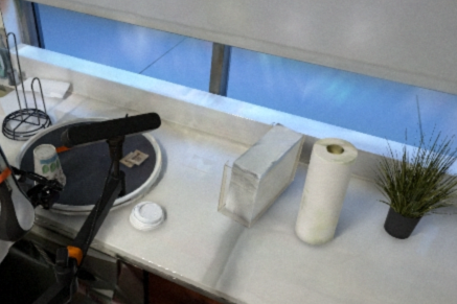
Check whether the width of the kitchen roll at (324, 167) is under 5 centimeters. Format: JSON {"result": false}
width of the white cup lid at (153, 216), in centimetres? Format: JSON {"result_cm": 9.5}
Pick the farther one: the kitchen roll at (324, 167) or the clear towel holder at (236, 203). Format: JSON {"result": "clear towel holder"}
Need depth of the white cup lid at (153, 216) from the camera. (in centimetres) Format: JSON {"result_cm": 120.2}
